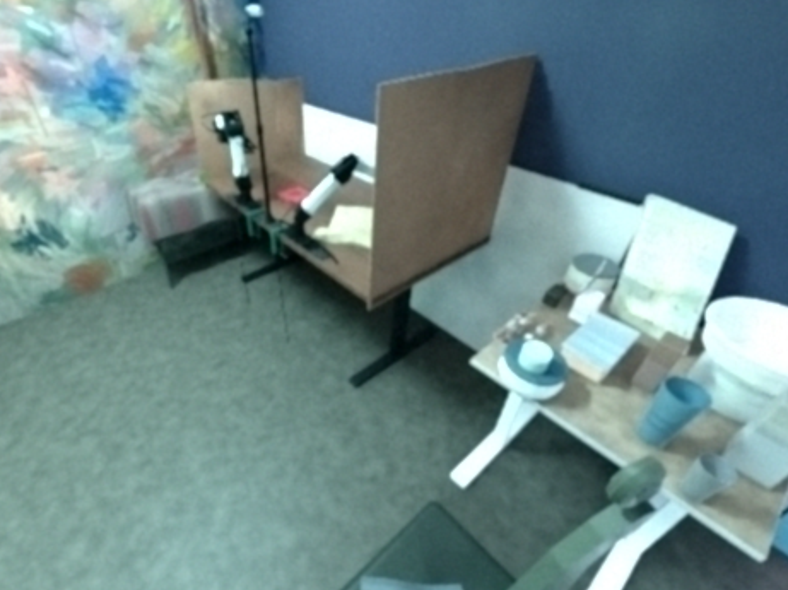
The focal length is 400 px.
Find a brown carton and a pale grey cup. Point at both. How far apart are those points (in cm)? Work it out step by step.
Brown carton: at (645, 373), depth ≈ 118.6 cm
Pale grey cup: at (722, 472), depth ≈ 92.1 cm
Offset across the image ≈ 17.8 cm
Depth offset = 118.6 - 92.1 = 26.5 cm
Total distance = √(offset across the image² + depth offset²) = √(17.8² + 26.5²) = 31.9 cm
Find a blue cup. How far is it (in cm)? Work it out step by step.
Pixel: (684, 394)
Edge pixels: (641, 438), (696, 383)
Span in the image = √((696 - 641)² + (438 - 383)²) = 78 px
Actual span ≈ 20.0 cm
Distance = focal length · actual span / span in the image = 400 · 20.0 / 78 = 102.6 cm
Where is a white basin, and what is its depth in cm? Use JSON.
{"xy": [773, 342], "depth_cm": 116.6}
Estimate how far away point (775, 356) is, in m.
1.145
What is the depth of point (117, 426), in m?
1.978
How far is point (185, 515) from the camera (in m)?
1.642
